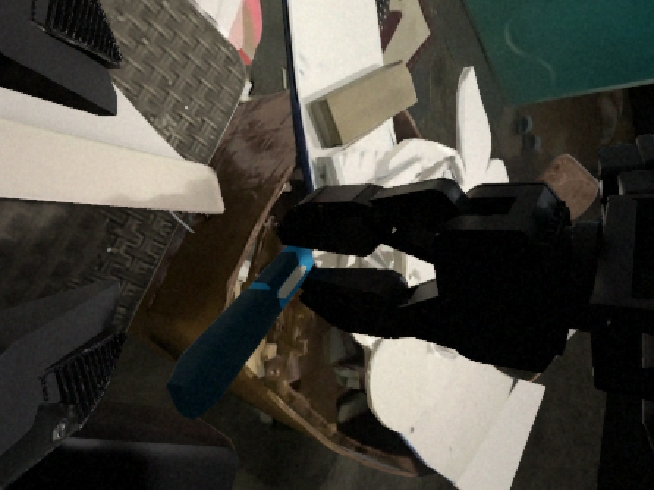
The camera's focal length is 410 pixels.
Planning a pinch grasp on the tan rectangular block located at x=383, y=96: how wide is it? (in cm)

5.9

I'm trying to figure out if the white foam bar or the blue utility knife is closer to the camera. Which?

blue utility knife

